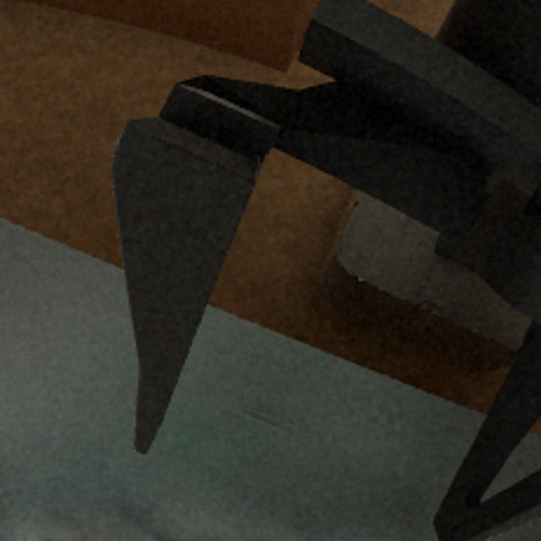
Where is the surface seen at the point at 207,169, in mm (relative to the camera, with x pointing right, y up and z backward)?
(-8, 13, -65)

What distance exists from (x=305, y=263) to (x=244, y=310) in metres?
0.19

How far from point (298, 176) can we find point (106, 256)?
0.53 meters

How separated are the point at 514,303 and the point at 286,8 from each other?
4.415 ft

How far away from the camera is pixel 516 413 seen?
0.13 metres

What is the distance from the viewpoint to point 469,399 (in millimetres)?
1161

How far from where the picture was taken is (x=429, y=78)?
0.06m

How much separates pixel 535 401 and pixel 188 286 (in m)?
0.11

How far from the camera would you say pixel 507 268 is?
0.08 m

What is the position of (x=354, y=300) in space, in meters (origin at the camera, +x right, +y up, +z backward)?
(0.177, -0.063, -1.062)

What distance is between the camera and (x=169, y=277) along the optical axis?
76 mm

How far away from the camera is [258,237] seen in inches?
49.08

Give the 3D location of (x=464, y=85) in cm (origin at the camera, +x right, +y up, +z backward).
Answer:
(2.6, 2.5, -6.3)

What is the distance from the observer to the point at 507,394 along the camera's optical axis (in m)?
0.14

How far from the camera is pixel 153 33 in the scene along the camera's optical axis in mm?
1461

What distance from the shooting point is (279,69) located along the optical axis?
1446mm
